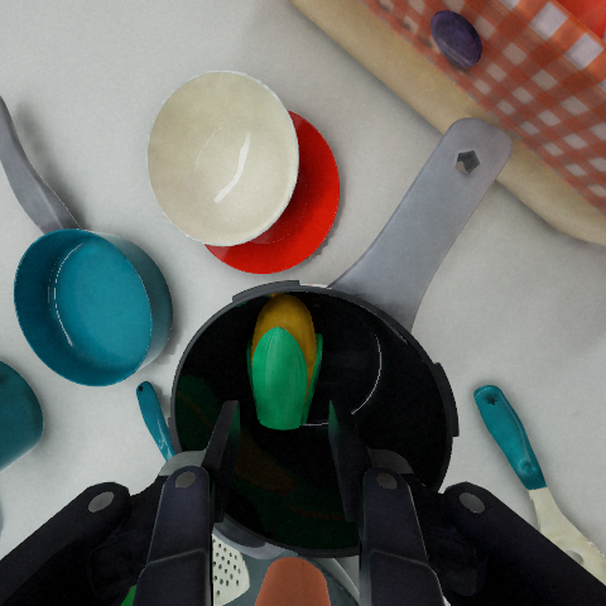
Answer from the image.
<question>From end to end, how long is the toy corn cob (mm)? Just the number.</question>
<answer>77</answer>
<question>Jaw opening for the toy corn cob (mm)? Just the number.</question>
<answer>45</answer>
<question>What's the z-distance of the pasta server from the camera (mm)? Just the number.</question>
<answer>176</answer>
<question>Which sits in front relative to the camera, the toy corn cob or the teal frying pan?</question>
<answer>toy corn cob</answer>
<question>Can the hand, opened 200 mm, get around the cream bowl at (221, 131)? Return a boolean.</question>
<answer>True</answer>
